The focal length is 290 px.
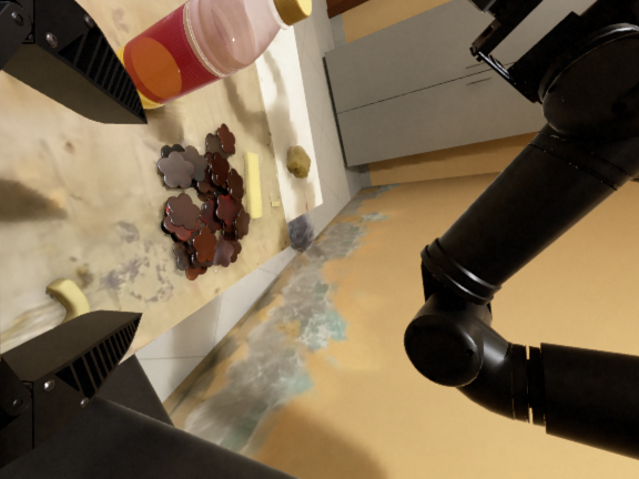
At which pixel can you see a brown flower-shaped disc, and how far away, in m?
[205, 252], 0.315 m

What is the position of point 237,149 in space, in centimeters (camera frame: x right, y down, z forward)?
(-11.8, -12.8, 40.2)

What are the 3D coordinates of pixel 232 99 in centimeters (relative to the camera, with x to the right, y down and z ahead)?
(-12.4, -19.6, 39.7)

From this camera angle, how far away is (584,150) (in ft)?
0.829

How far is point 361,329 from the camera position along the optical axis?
1.092 m

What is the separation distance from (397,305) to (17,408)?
120.3cm

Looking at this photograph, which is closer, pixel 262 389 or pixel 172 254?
pixel 172 254

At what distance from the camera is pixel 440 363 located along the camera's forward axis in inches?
12.66

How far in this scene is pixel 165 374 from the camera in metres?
0.910

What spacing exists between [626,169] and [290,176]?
0.407 meters

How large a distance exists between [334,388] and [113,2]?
36.67 inches

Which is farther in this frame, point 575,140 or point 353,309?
point 353,309

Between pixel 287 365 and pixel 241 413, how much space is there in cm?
20.7

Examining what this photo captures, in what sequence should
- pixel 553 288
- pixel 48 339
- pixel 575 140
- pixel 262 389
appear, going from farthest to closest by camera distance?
1. pixel 553 288
2. pixel 262 389
3. pixel 575 140
4. pixel 48 339

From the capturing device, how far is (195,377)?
38.48 inches

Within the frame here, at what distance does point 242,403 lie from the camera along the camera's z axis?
85.9cm

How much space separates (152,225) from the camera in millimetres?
273

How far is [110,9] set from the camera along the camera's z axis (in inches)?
9.63
